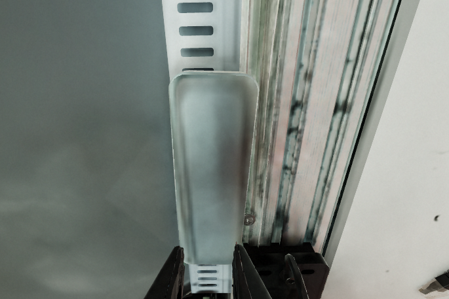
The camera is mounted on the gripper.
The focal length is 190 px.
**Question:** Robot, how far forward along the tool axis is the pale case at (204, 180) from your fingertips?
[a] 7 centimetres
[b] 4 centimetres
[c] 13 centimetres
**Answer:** [b]

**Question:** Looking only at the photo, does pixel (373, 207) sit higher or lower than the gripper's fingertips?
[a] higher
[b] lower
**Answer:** [a]

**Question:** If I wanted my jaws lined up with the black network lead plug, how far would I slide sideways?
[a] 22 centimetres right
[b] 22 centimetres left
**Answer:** [a]

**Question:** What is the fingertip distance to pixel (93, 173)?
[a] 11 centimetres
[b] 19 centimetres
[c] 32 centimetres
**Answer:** [a]

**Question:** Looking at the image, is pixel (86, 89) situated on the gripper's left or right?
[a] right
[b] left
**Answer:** [b]

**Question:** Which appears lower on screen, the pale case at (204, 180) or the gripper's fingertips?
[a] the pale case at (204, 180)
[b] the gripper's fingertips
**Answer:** [b]

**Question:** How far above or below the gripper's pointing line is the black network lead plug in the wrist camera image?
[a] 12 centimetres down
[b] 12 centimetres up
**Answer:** [a]

